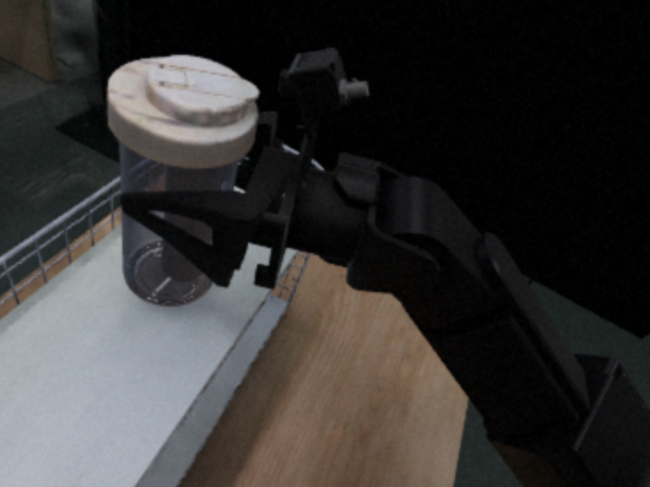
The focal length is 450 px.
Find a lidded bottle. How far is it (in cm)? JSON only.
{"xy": [176, 98], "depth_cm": 23.2}
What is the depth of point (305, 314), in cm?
66.0
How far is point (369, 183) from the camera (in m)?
0.279
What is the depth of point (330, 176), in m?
0.288
